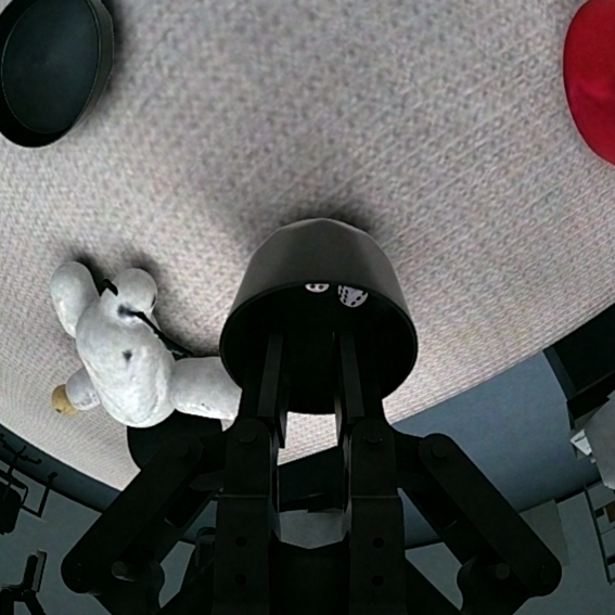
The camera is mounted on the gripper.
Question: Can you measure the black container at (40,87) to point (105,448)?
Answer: 436 mm.

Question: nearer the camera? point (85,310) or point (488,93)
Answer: Point (488,93).

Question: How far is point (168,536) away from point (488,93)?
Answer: 203 mm.

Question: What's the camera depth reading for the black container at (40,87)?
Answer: 97 mm.

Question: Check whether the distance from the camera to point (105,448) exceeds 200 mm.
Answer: Yep.

